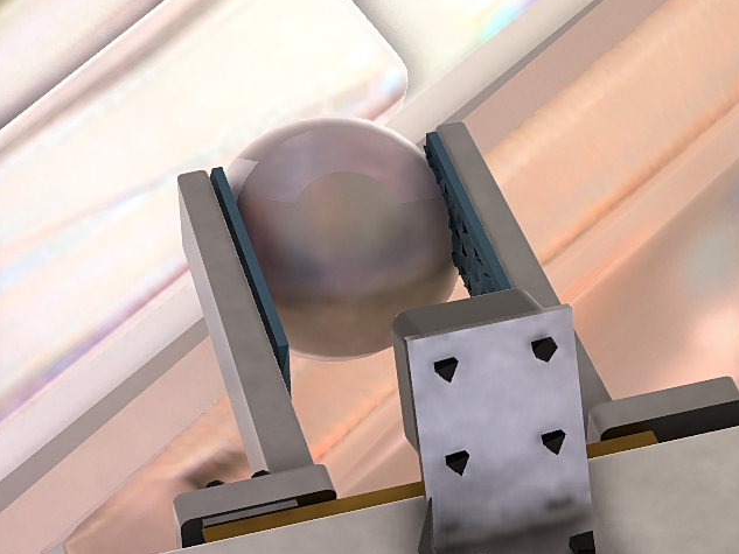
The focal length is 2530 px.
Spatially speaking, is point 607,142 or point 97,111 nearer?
point 97,111

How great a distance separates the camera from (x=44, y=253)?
59.3 centimetres

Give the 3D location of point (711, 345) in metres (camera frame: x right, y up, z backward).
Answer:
(0.114, -0.023, -0.844)

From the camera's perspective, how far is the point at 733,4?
68.6 cm

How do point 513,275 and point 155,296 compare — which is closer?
point 513,275

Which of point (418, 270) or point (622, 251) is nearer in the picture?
point (418, 270)

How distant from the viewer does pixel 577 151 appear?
67.9cm

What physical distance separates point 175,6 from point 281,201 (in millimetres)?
126

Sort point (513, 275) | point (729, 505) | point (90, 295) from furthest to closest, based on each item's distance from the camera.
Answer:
point (90, 295)
point (513, 275)
point (729, 505)

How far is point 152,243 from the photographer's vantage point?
59.4cm

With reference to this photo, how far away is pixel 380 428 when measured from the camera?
71.6 centimetres

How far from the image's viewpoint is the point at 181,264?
1.951 ft

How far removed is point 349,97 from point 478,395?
21.3cm

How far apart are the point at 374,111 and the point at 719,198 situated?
0.262 meters

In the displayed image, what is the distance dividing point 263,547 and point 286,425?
0.042m

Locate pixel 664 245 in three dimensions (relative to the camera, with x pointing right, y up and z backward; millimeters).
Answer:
(97, 10, -833)

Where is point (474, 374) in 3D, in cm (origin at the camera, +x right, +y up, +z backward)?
(1.6, -1.5, -39.7)

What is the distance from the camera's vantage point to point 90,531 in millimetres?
656

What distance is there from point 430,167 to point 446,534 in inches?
4.67

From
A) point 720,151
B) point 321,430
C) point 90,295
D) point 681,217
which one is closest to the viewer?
point 90,295

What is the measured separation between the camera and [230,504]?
420 mm

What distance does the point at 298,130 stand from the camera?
0.502m

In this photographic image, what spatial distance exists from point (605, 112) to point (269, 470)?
267 mm
